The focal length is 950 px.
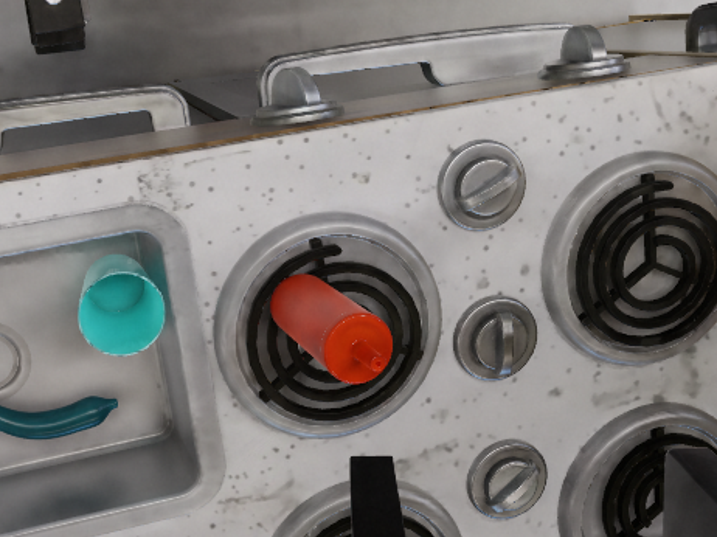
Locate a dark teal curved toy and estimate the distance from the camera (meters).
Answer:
(24, 421), 0.570 meters

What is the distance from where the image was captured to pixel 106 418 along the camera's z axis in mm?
599

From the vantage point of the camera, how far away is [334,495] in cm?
57.3

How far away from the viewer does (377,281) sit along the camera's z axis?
1.805ft

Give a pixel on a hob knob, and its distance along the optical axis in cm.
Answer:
(495, 346), 57.7 cm

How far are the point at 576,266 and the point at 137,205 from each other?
0.261m

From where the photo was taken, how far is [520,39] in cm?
68.6

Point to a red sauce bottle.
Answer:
[335, 346]

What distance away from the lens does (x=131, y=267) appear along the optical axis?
1.744 ft

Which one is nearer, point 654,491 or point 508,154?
point 508,154

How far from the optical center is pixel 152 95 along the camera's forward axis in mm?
619

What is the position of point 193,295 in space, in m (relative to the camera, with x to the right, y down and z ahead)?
(-0.092, 0.015, 0.526)

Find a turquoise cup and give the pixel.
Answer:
[109,326]

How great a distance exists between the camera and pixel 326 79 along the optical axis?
2.726 ft

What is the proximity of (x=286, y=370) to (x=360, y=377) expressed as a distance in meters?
0.094

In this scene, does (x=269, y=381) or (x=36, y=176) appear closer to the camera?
(x=36, y=176)

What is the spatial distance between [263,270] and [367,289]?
0.059 metres

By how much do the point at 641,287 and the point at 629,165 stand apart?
0.079 m

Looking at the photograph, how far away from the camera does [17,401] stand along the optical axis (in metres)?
0.580

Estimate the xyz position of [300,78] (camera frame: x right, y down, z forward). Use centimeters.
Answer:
(-3.4, -11.1, 55.4)

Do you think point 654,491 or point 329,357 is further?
point 654,491
